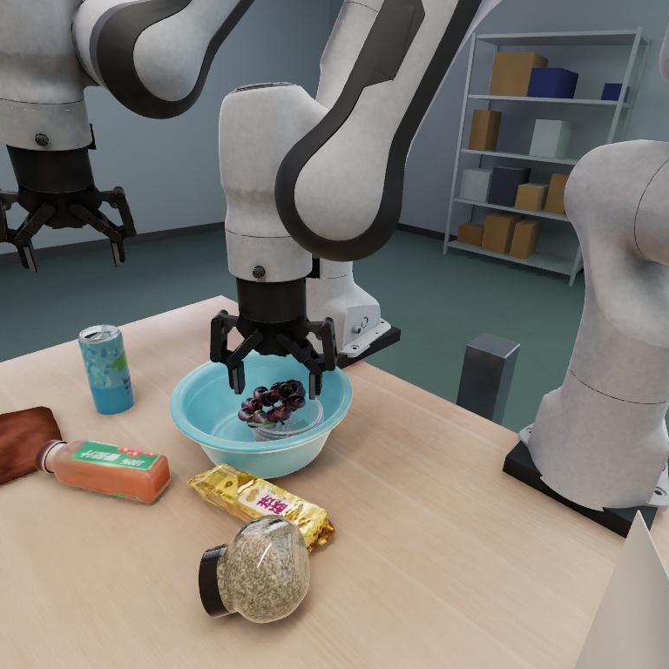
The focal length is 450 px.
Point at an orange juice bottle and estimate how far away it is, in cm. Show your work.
Pixel: (117, 479)
Edge pixels: (47, 456), (168, 481)
Apparent size = √((168 - 47)² + (481 - 456)²) = 124 px
Physical size ≈ 14.0 cm
Distance from the camera = focal length · physical size / apparent size = 450 · 14.0 / 124 = 50.8 cm
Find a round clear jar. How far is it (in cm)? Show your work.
Pixel: (270, 577)
Edge pixels: (217, 575), (309, 562)
Apparent size = √((309 - 217)² + (575 - 562)²) = 93 px
Physical size ≈ 8.0 cm
Distance from the camera = focal length · physical size / apparent size = 450 · 8.0 / 93 = 38.7 cm
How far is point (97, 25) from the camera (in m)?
0.41
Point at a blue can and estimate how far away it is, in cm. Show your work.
Pixel: (101, 369)
Edge pixels: (97, 325), (119, 413)
Apparent size = √((119 - 97)² + (413 - 325)²) = 91 px
Physical size ≈ 12.8 cm
Distance from the camera = focal length · physical size / apparent size = 450 · 12.8 / 91 = 63.3 cm
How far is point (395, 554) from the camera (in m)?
0.47
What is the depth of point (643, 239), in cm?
42.2
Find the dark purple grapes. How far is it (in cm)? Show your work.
Pixel: (263, 397)
Edge pixels: (237, 414), (303, 398)
Apparent size = √((303 - 237)² + (414 - 398)²) = 68 px
Physical size ≈ 7.8 cm
Distance from the camera = focal length · physical size / apparent size = 450 · 7.8 / 68 = 51.6 cm
